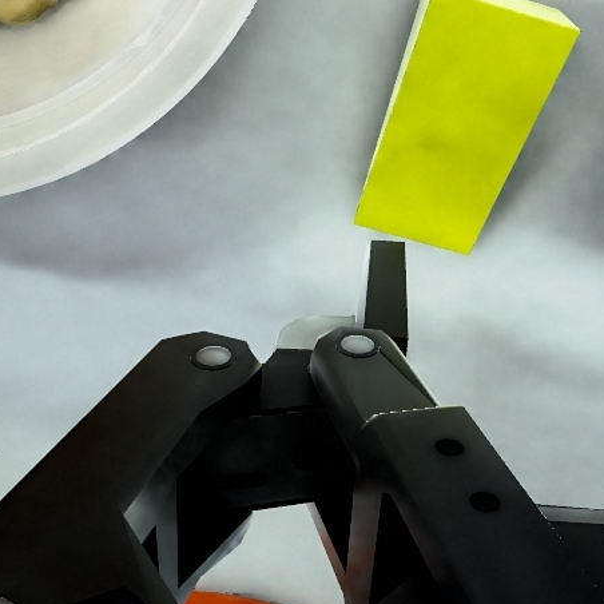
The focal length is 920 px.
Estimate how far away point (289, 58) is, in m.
0.209
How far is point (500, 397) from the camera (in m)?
0.246
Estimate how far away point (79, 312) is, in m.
0.239
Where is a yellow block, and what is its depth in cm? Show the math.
Location: (459, 139)
Edge pixels: (391, 97), (527, 138)
Size in pixels = sqrt((527 - 391)^2 + (138 - 97)^2) = 142 px
Real size ≈ 3.1 cm
Depth = focal length * real size / size in pixels = 920 * 3.1 / 142 = 20.1 cm
